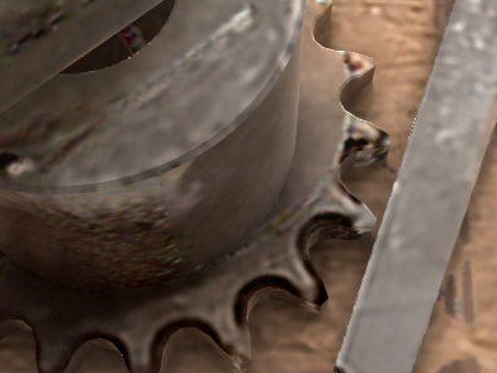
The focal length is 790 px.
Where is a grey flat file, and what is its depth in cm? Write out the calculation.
Pixel: (435, 185)
Edge pixels: (374, 243), (447, 267)
Size in pixels = √((447 − 374)² + (267 − 243)²) = 77 px
Real size ≈ 2.1 cm
Distance = focal length × real size / size in pixels = 790 × 2.1 / 77 = 21.5 cm
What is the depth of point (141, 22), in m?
0.218
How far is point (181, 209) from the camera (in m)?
0.176
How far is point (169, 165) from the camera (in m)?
0.157
